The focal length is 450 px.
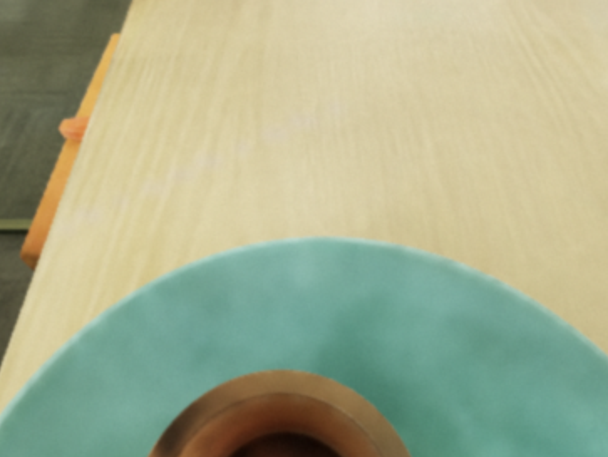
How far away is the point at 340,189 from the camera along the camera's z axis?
23.1cm

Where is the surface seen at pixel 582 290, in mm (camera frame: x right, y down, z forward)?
(125, 29, 197)

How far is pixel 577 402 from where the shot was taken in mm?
119

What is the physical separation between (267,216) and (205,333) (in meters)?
0.089

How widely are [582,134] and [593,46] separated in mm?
90

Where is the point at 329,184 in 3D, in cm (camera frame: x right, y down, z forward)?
(1.3, -2.1, 23.3)

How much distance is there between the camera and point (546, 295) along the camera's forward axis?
19.6 centimetres

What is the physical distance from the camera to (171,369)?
142mm

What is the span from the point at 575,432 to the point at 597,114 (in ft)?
0.693

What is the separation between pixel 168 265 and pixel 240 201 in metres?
0.048

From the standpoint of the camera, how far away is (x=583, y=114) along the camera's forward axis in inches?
10.42

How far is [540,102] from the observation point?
10.65 inches

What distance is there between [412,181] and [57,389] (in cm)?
18.4

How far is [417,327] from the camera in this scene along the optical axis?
146mm

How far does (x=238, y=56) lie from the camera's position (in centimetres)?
29.6

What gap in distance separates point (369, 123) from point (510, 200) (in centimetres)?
8.8

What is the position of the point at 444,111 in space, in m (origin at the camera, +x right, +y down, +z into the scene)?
(0.083, -0.066, 0.266)

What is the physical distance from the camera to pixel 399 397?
15.9 centimetres
